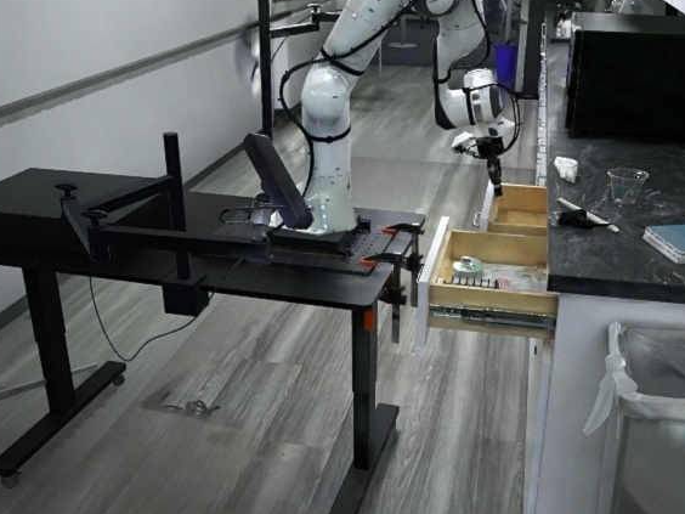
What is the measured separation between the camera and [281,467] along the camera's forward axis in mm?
2385

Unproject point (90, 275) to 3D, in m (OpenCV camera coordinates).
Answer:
(-0.590, 0.042, 1.899)

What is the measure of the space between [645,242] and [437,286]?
479 mm

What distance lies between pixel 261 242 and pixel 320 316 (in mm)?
2115

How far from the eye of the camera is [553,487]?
5.823ft

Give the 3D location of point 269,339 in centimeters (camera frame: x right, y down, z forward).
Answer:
(-28.3, 32.1, 310.4)

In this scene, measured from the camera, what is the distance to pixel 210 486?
2310 mm

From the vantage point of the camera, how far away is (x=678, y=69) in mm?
2411

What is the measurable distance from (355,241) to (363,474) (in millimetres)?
677

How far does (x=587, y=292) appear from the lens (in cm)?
156.1

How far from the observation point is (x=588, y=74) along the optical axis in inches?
97.96

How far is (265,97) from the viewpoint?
7.230 feet

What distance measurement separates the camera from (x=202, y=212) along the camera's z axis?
2.26m

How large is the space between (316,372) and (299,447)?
0.44 metres

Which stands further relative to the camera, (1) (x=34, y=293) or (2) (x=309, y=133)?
(1) (x=34, y=293)

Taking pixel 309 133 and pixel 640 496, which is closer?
pixel 640 496

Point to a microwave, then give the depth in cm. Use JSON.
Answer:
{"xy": [624, 73], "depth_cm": 245.7}

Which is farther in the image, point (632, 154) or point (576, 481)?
point (632, 154)
